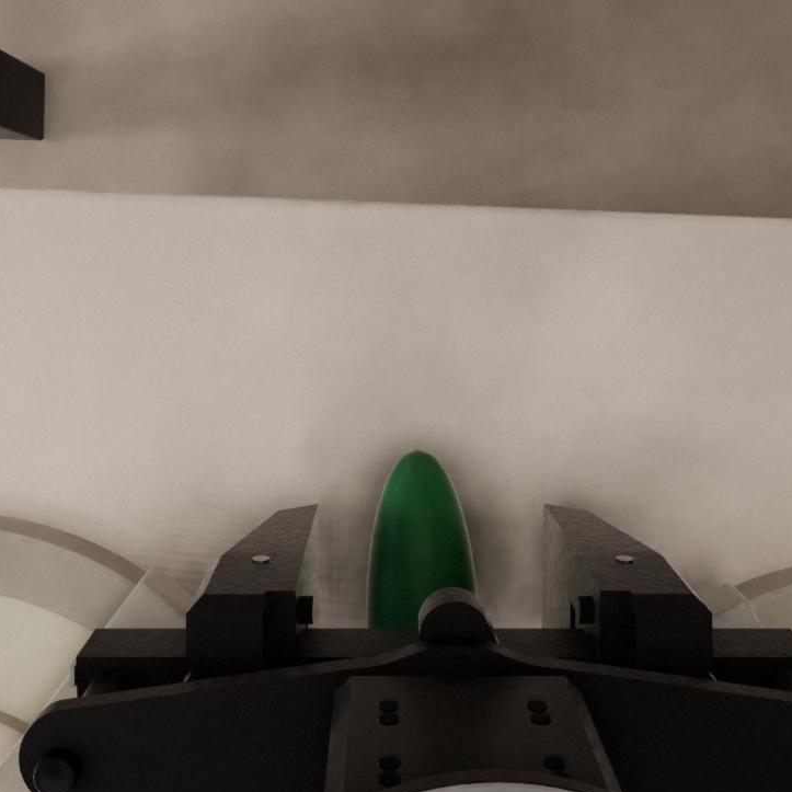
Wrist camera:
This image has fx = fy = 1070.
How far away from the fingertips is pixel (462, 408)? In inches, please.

1.2 inches, roughly.

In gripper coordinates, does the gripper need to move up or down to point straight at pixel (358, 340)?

It's up.

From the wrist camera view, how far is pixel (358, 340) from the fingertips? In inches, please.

Estimated at 1.7 inches.

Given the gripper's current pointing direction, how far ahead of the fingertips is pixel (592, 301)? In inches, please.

Pixel (592, 301) is 0.3 inches ahead.

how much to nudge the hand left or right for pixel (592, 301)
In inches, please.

1.2 inches to the right.

